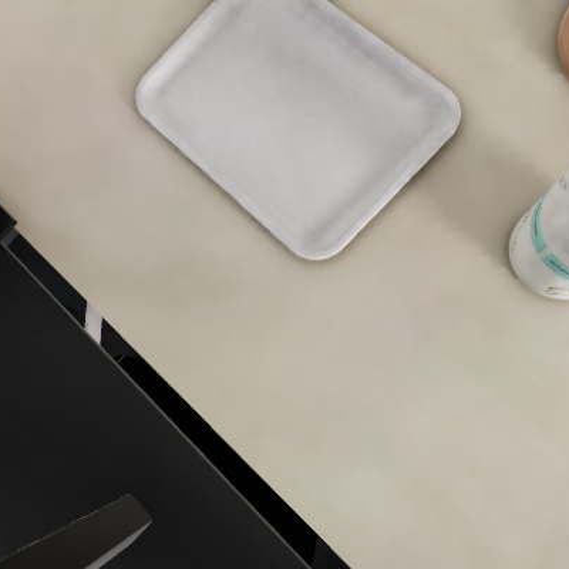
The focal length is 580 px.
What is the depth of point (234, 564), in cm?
46.0
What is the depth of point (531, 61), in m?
0.506
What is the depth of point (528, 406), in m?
0.461
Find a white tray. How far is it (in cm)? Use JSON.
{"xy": [285, 93], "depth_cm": 54.7}
